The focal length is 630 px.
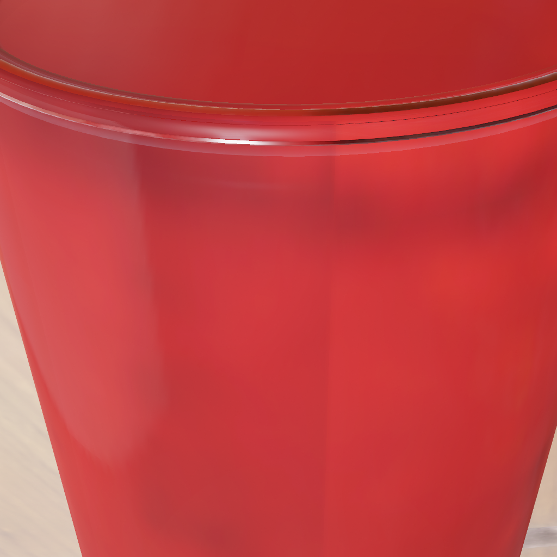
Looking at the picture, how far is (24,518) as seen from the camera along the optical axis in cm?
21.1

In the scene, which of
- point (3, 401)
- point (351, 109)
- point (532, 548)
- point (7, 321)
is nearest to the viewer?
point (351, 109)

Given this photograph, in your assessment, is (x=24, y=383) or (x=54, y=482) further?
(x=54, y=482)

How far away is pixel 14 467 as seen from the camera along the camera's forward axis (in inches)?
7.23

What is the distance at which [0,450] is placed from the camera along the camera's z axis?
176 millimetres

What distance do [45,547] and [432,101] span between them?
24.3 cm

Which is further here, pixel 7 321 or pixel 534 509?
pixel 534 509

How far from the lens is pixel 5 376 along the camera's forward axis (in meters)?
0.149

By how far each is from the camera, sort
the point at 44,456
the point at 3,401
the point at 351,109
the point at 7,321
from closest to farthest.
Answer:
the point at 351,109 → the point at 7,321 → the point at 3,401 → the point at 44,456

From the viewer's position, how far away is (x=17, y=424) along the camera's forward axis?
6.51 inches

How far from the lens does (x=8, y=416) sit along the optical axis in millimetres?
162

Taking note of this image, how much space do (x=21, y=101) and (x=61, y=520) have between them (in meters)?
0.206

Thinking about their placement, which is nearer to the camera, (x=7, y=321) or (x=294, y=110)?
(x=294, y=110)

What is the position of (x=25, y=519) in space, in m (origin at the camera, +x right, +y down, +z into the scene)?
(-0.085, 0.081, 0.212)

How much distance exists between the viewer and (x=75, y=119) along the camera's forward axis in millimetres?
34

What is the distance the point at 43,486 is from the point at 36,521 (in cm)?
2.9

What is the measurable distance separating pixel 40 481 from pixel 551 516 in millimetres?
159

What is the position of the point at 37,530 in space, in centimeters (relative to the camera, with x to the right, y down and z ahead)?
(-8.3, 8.7, 21.8)

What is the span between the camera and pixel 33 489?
194 mm

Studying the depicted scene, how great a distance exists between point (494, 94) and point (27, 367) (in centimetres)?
13.6

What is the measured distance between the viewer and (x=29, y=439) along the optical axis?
17.1cm

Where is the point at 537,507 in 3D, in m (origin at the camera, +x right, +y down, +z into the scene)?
(0.080, 0.071, 0.197)

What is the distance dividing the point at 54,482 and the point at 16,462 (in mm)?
15
